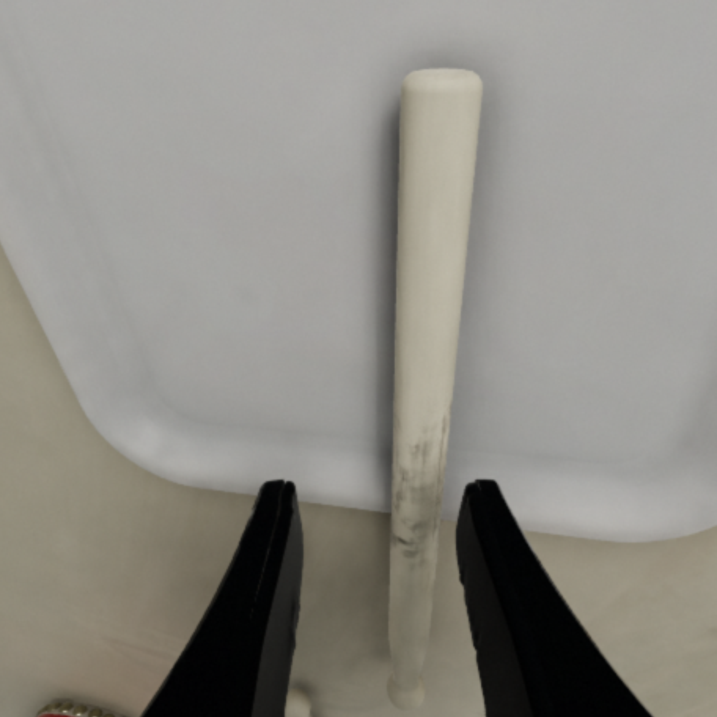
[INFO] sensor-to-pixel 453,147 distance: 9 centimeters.
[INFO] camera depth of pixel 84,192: 14 centimeters.
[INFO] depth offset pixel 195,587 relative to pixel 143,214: 11 centimeters.
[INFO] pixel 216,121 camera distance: 12 centimeters.
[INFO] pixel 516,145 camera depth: 11 centimeters.
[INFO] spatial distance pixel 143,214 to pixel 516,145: 9 centimeters.
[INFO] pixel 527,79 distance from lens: 10 centimeters.
